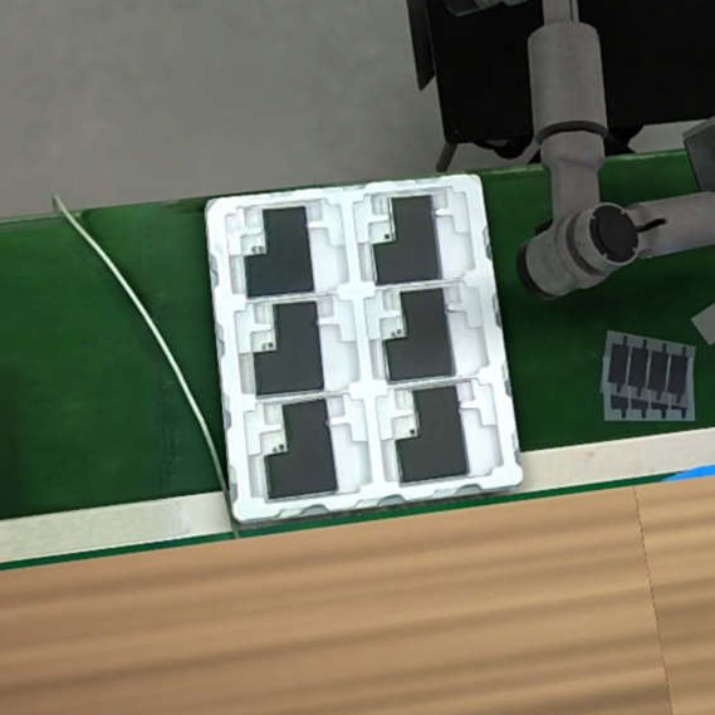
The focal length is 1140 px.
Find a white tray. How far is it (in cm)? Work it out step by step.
Position in the image: (381, 403)
Endpoints: (339, 187), (379, 506)
Apparent size = √((379 - 339)² + (506 - 187)²) = 321 px
Actual size ≈ 32.0 cm
Depth = focal length × actual size / apparent size = 1140 × 32.0 / 321 = 113.6 cm
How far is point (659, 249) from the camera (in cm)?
88.7
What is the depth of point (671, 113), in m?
1.693
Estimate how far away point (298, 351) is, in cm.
112.7
